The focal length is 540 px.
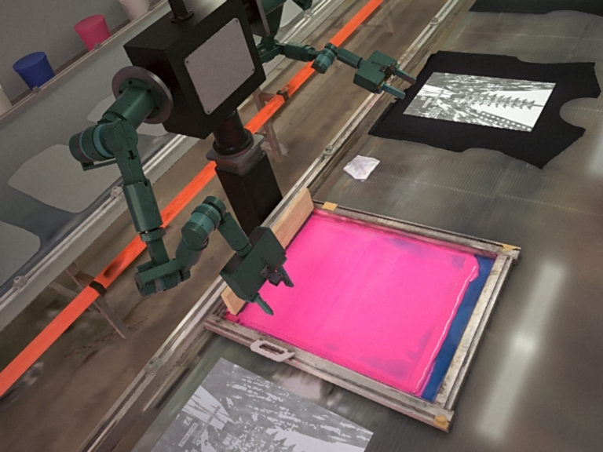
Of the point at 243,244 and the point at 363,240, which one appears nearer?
the point at 243,244

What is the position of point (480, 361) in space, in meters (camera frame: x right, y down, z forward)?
(0.444, 0.337, 1.334)

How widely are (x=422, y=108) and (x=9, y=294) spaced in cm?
168.9

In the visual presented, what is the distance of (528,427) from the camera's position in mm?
1198

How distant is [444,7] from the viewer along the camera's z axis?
103.39 inches

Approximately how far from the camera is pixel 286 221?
1.696m

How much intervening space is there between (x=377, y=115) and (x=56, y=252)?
135.3 cm

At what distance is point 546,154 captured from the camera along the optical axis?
1.786m

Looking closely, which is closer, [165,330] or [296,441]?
[296,441]

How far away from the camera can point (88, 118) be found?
2.765m

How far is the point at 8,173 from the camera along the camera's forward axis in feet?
8.444

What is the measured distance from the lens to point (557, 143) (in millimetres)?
1808

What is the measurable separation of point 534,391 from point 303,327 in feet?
2.003

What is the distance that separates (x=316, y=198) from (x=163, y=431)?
36.01 inches

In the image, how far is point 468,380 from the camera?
1.306m

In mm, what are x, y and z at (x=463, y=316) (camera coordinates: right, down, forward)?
(432, 241, 1428)

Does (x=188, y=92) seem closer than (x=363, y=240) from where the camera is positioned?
Yes
